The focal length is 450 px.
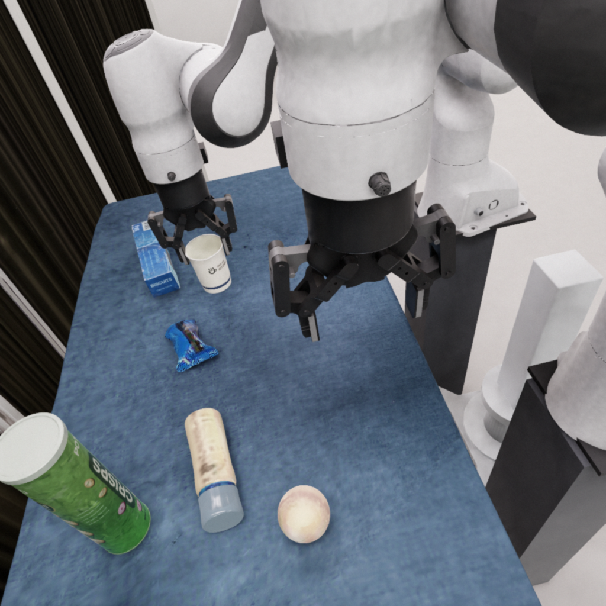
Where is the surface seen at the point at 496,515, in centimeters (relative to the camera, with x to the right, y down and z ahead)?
(23.7, 26.0, 55.7)

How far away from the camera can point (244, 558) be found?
561 mm

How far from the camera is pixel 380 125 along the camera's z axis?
227 millimetres

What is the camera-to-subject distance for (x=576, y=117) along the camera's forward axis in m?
0.17

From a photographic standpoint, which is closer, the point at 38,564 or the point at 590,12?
the point at 590,12

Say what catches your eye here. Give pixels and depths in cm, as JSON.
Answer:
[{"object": "blue wrapped snack packet", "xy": [189, 339], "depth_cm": 79.2}, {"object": "cylinder", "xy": [205, 434], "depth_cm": 62.9}, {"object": "green can", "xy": [77, 475], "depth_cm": 46.3}, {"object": "blue cookie box", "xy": [145, 239], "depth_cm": 97.6}, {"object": "ball", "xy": [309, 514], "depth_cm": 52.8}, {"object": "white paper cup", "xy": [200, 255], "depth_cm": 82.0}]

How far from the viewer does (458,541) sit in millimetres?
542

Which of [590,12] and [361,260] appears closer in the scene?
[590,12]

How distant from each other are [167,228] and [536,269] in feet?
2.62

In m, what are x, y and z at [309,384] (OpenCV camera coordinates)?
(0.010, 0.130, 0.725)

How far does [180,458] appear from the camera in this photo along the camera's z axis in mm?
666

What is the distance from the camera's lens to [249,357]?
780 mm

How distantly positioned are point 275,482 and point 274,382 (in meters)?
0.16

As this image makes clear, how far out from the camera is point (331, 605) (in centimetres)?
51.4

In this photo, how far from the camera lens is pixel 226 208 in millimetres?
726

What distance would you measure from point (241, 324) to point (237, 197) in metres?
0.43

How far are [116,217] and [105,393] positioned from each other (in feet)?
1.80
